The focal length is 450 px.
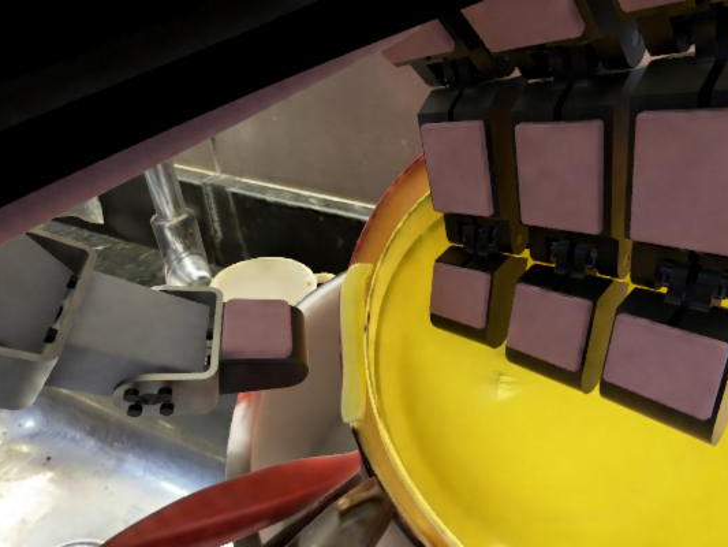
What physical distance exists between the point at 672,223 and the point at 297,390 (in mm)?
205

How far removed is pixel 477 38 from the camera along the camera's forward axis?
0.380ft

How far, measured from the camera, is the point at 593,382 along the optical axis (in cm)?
12.9

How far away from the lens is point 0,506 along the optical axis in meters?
0.453

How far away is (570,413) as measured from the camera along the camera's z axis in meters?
0.189

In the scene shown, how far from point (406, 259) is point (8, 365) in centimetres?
12.4

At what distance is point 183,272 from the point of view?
0.372 metres

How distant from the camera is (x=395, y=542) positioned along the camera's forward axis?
0.149m

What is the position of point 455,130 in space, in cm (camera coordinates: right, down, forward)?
(2.8, -4.3, 13.3)

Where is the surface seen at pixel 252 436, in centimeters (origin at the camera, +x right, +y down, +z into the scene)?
(-4.4, 6.5, 18.0)

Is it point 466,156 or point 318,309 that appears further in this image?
point 318,309

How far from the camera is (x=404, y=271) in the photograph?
18.0cm

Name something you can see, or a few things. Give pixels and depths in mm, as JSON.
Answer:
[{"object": "chrome tap", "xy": [172, 219], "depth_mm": 386}, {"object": "red utensil", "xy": [291, 497], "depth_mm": 155}]

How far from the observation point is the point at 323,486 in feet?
0.565

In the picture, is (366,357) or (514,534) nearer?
(366,357)

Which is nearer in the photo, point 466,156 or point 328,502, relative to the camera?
point 466,156

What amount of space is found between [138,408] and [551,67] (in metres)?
0.146

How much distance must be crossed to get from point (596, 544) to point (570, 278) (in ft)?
0.349
